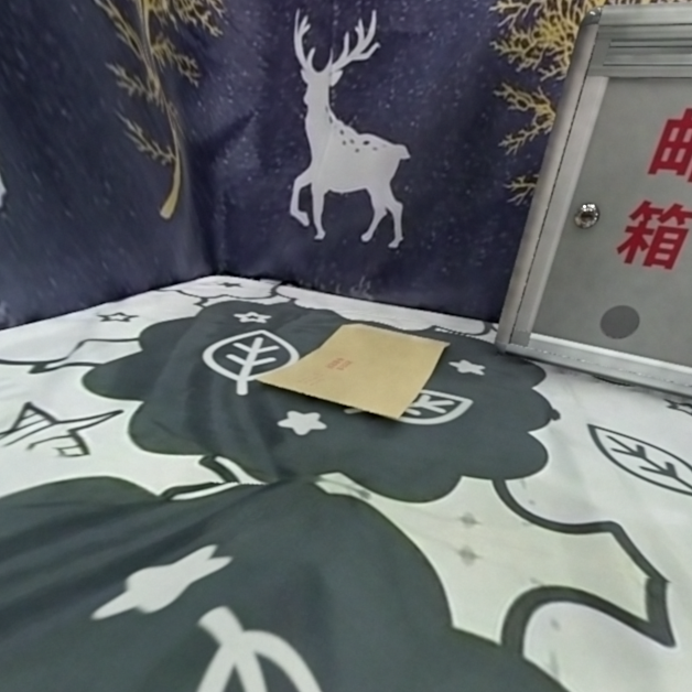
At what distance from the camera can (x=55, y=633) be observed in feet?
0.389

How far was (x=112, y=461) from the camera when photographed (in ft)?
0.671

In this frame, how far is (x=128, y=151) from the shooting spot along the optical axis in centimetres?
44.5

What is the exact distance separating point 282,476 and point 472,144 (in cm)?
48.0

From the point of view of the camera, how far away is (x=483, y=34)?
1.590 ft

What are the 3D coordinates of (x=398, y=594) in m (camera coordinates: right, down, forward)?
(0.020, 0.097, 0.139)

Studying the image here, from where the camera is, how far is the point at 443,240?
56.7 centimetres

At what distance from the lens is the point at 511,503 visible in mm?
197

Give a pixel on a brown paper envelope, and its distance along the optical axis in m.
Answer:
(376, 363), 0.369 m

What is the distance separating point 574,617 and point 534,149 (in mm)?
526

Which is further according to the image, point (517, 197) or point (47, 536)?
point (517, 197)

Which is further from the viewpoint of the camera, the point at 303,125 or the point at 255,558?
the point at 303,125

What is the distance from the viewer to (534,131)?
51.9 cm

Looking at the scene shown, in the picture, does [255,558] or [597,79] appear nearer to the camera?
[255,558]

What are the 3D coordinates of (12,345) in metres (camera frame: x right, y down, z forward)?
(-0.258, 0.007, 0.334)

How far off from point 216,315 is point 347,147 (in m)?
0.275

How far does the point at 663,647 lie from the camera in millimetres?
125

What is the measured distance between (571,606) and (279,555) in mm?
118
